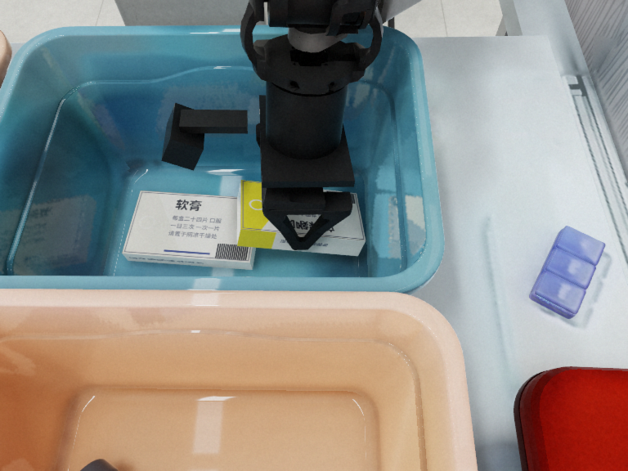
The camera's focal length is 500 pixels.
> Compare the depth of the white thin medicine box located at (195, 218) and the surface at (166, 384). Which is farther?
The white thin medicine box located at (195, 218)
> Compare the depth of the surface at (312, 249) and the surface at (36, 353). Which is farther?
The surface at (312, 249)
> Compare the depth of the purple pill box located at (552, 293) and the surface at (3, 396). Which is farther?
The purple pill box located at (552, 293)
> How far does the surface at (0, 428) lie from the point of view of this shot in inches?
13.6 inches
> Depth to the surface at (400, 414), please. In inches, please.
13.4 inches
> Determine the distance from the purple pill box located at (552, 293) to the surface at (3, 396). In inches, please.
17.5 inches
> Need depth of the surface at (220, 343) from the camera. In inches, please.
12.9 inches
